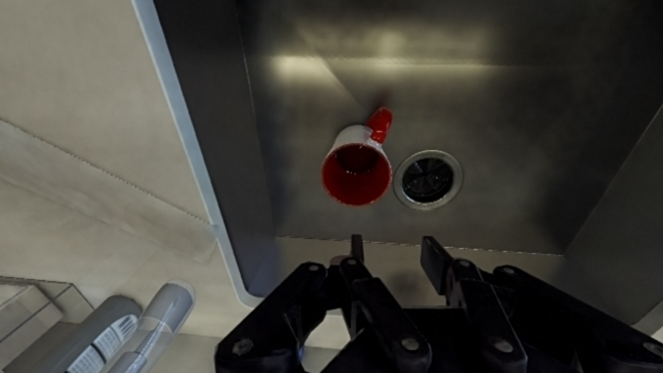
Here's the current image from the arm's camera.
in-plane offset from the gripper's centerline to the flat whitish rectangle at column 77, row 176: left: 314 mm, then up: 34 mm
the clear soap pump bottle at column 137, row 351 distance (gripper tips): 315 mm
